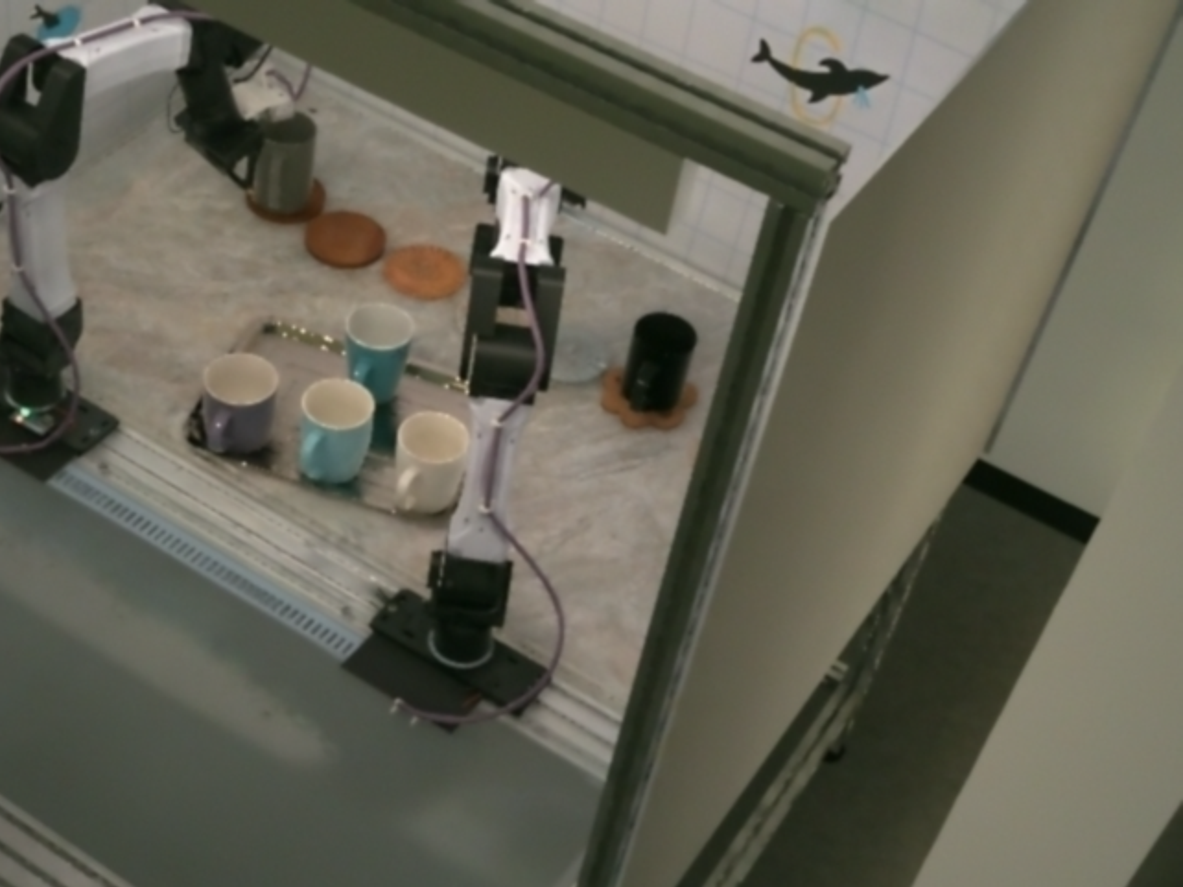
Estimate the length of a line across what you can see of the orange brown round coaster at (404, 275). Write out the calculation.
Real span ≈ 11.0 cm
Edge pixels: (383, 272), (466, 272)
Apparent span = 466 - 383 = 83 px
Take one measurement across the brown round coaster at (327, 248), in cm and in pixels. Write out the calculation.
Real span ≈ 10.9 cm
Edge pixels: (304, 239), (386, 239)
Apparent span = 386 - 304 = 82 px
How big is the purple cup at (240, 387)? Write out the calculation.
Real span ≈ 11.5 cm
Edge pixels: (240, 354), (240, 451)
Apparent span = 451 - 354 = 97 px
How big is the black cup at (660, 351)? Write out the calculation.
Real span ≈ 12.4 cm
Edge pixels: (646, 411), (670, 313)
Apparent span = √((670 - 646)² + (411 - 313)²) = 101 px
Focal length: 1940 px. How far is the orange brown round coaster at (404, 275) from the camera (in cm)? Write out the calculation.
Depth = focal length · real span / apparent span = 1940 · 11.0 / 83 = 257.1 cm
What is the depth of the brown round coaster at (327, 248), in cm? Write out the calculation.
Depth = focal length · real span / apparent span = 1940 · 10.9 / 82 = 257.9 cm
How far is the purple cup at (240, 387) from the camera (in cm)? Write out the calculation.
Depth = focal length · real span / apparent span = 1940 · 11.5 / 97 = 230.0 cm
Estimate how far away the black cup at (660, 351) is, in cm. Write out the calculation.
Depth = focal length · real span / apparent span = 1940 · 12.4 / 101 = 238.2 cm
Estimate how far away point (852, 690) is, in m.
2.964
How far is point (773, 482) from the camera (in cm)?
143.9
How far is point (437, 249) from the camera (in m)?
2.592
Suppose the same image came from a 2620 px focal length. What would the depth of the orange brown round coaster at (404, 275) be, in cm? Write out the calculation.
Depth = focal length · real span / apparent span = 2620 · 11.0 / 83 = 347.2 cm
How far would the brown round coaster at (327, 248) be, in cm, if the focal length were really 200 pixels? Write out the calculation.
Depth = focal length · real span / apparent span = 200 · 10.9 / 82 = 26.6 cm
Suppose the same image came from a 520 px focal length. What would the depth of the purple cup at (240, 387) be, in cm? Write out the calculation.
Depth = focal length · real span / apparent span = 520 · 11.5 / 97 = 61.6 cm
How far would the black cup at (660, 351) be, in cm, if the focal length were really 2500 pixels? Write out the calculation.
Depth = focal length · real span / apparent span = 2500 · 12.4 / 101 = 306.9 cm
